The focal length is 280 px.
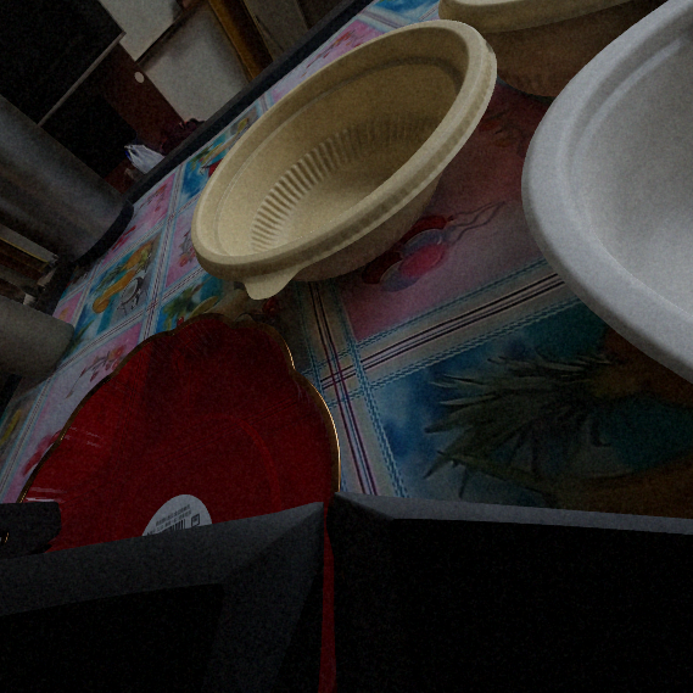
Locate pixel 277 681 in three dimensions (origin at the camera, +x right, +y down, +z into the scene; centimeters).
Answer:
(-1.2, 5.3, 4.4)

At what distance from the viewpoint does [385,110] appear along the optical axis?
158mm

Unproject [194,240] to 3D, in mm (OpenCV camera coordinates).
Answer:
(-76, -52, 130)

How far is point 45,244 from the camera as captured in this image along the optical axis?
34.0 cm

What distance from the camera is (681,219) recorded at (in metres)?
0.092

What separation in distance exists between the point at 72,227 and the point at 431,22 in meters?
0.446

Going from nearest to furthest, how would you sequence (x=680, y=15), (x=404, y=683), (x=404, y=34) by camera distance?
(x=404, y=683) < (x=680, y=15) < (x=404, y=34)

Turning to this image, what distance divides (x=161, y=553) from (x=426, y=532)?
31 millimetres

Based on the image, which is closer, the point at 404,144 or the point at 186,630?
the point at 186,630

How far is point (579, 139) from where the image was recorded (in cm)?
7.4

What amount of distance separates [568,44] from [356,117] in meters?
0.103

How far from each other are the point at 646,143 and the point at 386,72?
122mm

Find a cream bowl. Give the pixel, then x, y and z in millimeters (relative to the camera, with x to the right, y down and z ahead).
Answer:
(387, 109), at (21, -135, 157)

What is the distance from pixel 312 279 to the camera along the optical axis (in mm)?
134

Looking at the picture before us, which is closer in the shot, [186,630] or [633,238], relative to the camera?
[186,630]

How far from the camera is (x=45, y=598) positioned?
0.011 m

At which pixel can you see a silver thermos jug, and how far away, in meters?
(43, 210), 0.310 meters

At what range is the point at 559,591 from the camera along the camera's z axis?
0.023 meters

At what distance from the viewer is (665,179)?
0.091m
